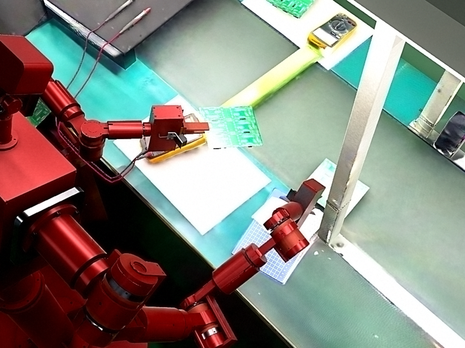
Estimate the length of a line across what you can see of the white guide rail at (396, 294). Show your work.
Actual size ≈ 4.8 cm
Opposite edges: (391, 301), (403, 288)
Apparent size = √((403 - 391)² + (301 - 288)²) = 18 px
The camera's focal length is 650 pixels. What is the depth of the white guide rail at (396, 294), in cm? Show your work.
Depth = focal length × actual size / apparent size = 650 × 4.8 / 18 = 173.3 cm
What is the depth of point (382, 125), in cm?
193.4
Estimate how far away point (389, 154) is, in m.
1.886
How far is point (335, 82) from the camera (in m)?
2.008
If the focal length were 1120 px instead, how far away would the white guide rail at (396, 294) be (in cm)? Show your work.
Depth = focal length × actual size / apparent size = 1120 × 4.8 / 18 = 298.7 cm
